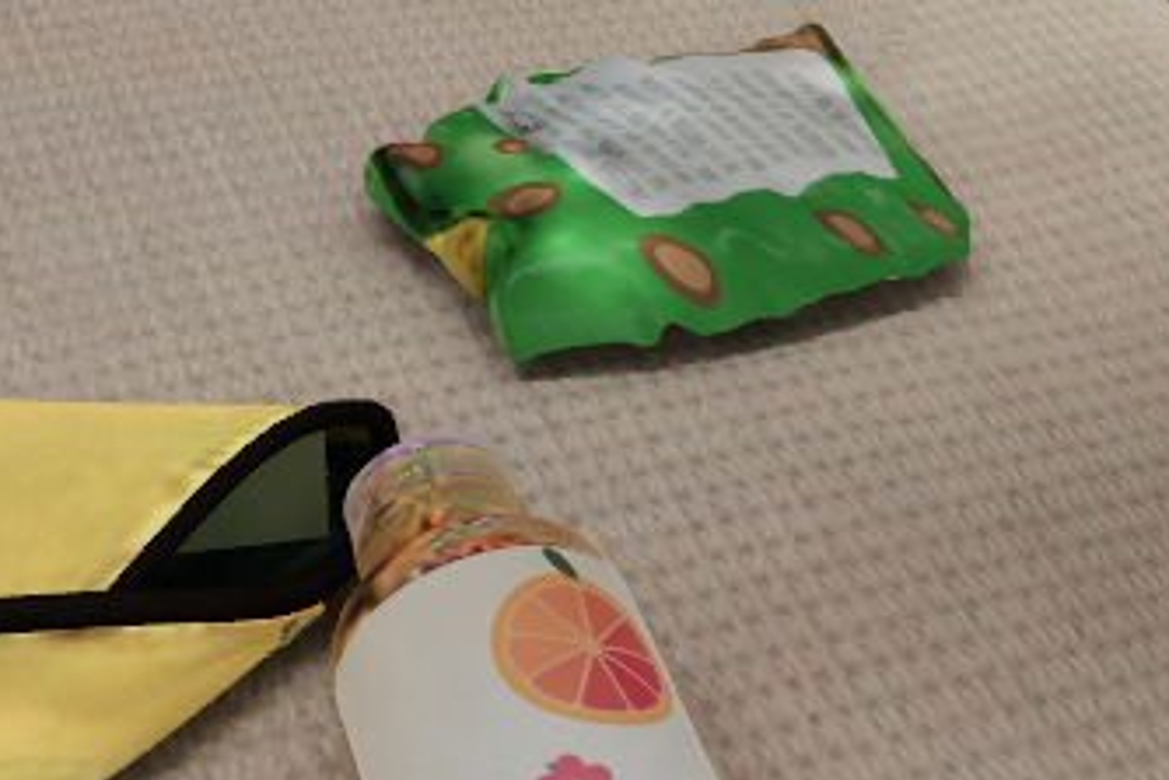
Estimate the actual length of the green snack packet at (691, 173).
A. 31.2 centimetres
B. 15.7 centimetres
B. 15.7 centimetres
What's the range from the camera to the green snack packet at (691, 173)?
A. 245.4 centimetres
B. 55.1 centimetres
C. 90.6 centimetres
D. 149.1 centimetres
B. 55.1 centimetres
